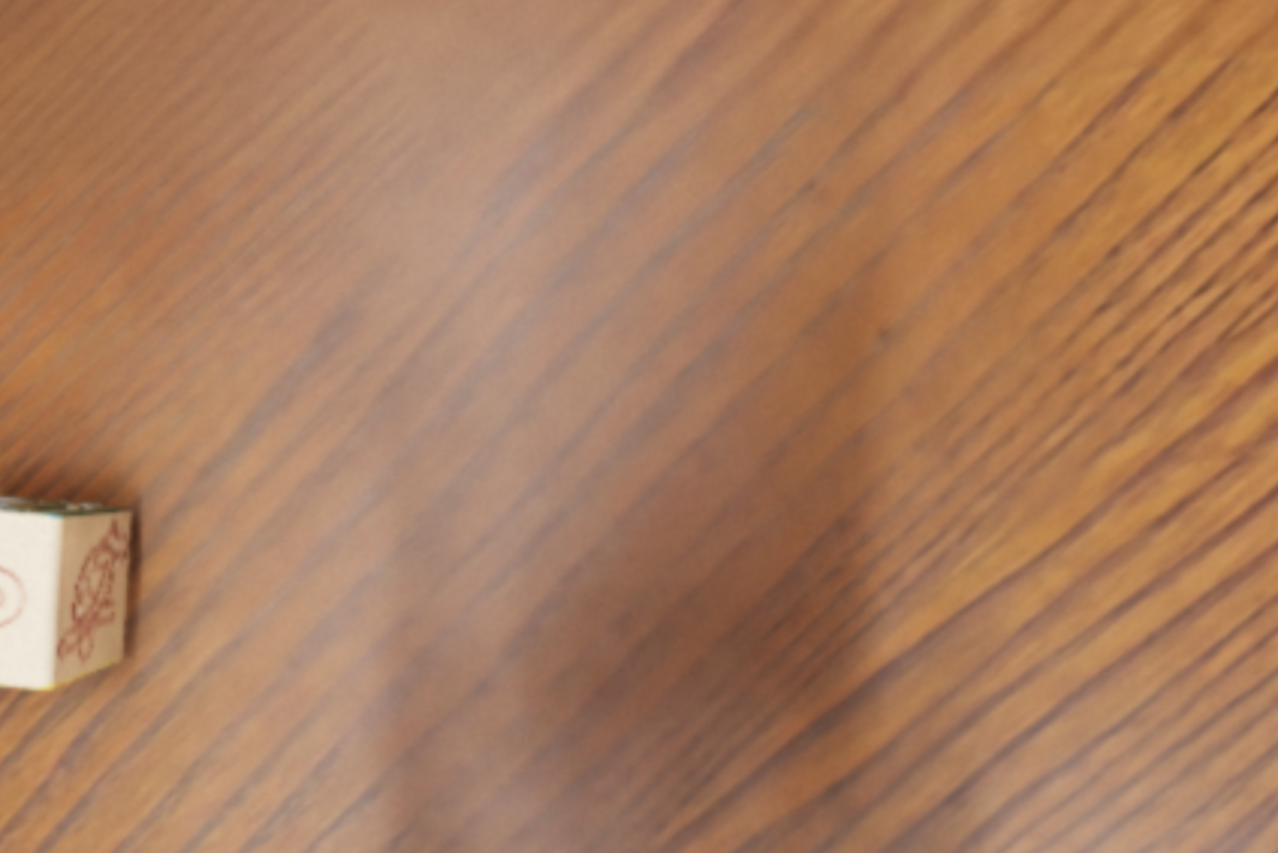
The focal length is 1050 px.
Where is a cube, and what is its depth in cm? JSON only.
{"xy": [4, 622], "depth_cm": 17.7}
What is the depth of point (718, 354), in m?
0.201
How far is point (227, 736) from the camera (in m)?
0.208
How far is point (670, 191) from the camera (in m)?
0.199
